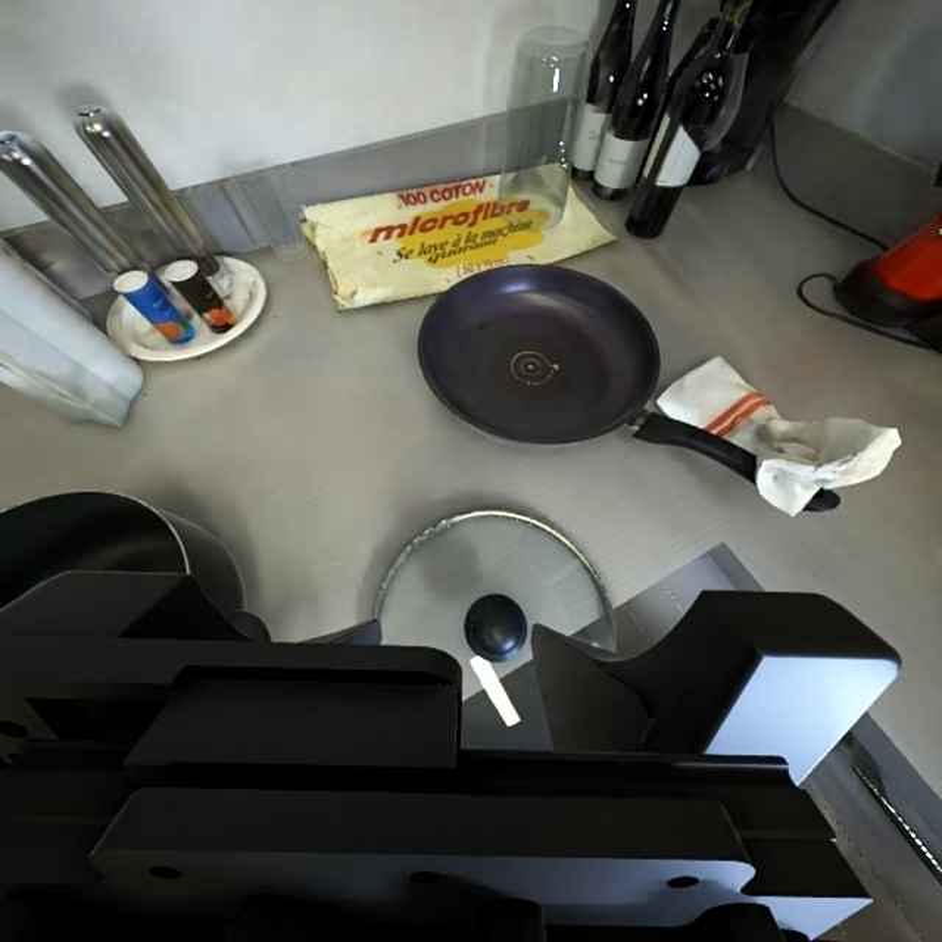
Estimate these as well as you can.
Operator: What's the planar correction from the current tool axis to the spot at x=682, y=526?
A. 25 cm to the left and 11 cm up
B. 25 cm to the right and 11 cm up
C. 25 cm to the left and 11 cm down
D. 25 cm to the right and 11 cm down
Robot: D.
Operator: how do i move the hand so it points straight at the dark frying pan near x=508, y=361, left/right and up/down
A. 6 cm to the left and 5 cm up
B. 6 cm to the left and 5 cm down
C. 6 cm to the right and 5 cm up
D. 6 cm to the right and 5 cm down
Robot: C.
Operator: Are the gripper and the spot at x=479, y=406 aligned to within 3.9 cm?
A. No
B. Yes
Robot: B.
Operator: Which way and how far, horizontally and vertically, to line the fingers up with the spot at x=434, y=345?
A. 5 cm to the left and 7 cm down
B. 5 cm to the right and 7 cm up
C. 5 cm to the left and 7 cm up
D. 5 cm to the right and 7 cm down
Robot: C.
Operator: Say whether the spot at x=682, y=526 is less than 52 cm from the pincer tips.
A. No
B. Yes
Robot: B.
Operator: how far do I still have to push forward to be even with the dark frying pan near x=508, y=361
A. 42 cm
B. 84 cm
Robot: A.
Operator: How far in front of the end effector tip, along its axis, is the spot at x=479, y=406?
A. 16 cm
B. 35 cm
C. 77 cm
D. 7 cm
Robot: B.
